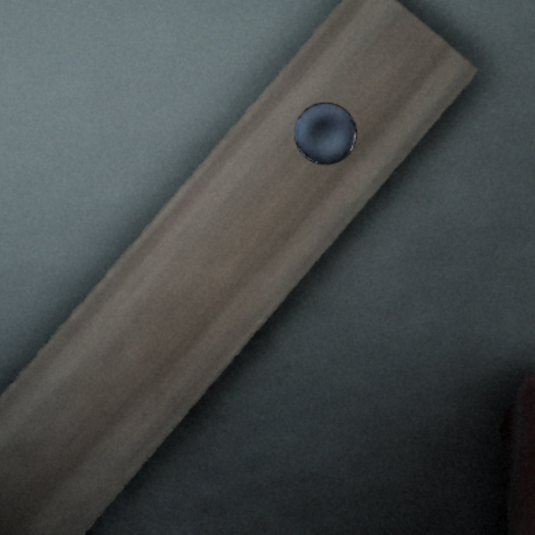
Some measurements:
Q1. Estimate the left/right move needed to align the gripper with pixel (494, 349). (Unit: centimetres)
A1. 3.9 cm to the right.

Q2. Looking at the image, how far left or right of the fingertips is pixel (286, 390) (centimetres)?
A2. Approximately 1.3 cm to the right.

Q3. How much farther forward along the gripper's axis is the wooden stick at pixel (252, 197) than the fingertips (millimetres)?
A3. Approx. 10 mm.

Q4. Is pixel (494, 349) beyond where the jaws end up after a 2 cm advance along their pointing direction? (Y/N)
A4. N

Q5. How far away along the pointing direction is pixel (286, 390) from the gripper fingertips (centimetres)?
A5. 0.5 cm ahead.

